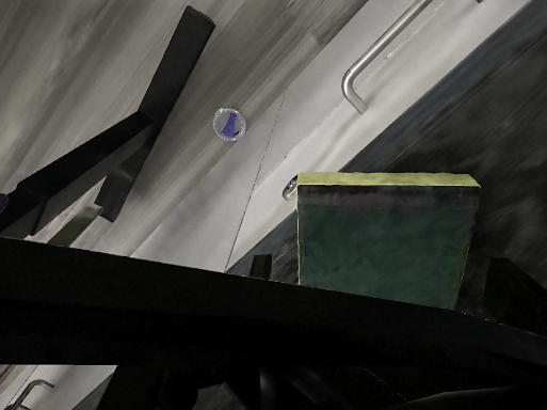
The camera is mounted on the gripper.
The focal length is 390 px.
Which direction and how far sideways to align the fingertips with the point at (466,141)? right: 0.040 metres
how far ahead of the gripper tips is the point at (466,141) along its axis roughly 0.015 metres
